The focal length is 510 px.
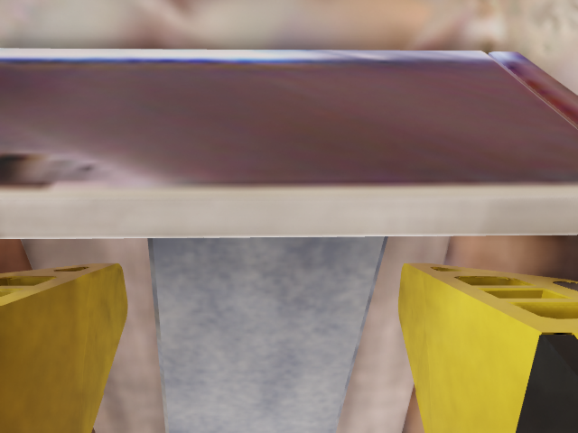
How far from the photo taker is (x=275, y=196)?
73mm

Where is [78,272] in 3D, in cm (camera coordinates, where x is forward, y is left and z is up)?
(10.4, 4.3, -1.1)

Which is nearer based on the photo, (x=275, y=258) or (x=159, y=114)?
(x=159, y=114)

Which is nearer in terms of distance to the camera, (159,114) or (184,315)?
(159,114)

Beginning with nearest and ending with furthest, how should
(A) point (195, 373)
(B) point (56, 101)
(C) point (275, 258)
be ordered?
(B) point (56, 101) → (C) point (275, 258) → (A) point (195, 373)

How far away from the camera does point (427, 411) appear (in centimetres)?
10.3

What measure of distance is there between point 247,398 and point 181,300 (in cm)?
4.7

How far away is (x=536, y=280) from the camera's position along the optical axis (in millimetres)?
94

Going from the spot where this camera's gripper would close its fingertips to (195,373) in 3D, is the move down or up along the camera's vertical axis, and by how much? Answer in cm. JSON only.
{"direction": "down", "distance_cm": 2.9}

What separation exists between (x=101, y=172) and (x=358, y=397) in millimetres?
155

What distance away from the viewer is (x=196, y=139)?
0.277 ft

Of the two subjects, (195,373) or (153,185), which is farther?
(195,373)

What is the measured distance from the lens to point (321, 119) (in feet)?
0.301

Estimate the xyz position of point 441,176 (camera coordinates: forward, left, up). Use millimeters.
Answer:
(77, -23, 6)

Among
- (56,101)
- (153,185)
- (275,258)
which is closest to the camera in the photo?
(153,185)

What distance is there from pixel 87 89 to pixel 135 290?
0.076 metres

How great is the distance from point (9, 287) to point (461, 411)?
8.0 cm

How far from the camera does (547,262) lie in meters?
0.105

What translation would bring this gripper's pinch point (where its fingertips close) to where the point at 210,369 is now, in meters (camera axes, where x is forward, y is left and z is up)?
(0.027, 0.017, -0.028)

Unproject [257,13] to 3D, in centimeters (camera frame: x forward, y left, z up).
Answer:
(11.8, 0.7, 4.7)

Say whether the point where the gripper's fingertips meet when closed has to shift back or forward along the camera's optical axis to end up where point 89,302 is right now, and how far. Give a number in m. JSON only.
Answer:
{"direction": "back", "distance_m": 0.020}

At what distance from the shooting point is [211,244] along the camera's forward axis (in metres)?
0.122

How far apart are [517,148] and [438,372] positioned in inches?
1.71

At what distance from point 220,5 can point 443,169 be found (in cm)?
6.8

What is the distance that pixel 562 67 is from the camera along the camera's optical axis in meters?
0.130

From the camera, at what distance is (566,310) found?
0.251 ft

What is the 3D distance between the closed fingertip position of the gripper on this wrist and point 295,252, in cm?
1.2
